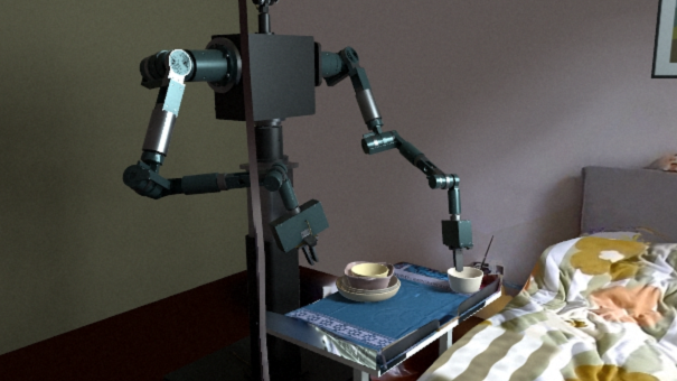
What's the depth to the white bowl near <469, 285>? 187 cm
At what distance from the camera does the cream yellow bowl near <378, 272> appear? 193 cm
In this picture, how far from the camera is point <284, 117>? 198 cm
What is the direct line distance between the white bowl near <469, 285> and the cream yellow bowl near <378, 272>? 29 cm
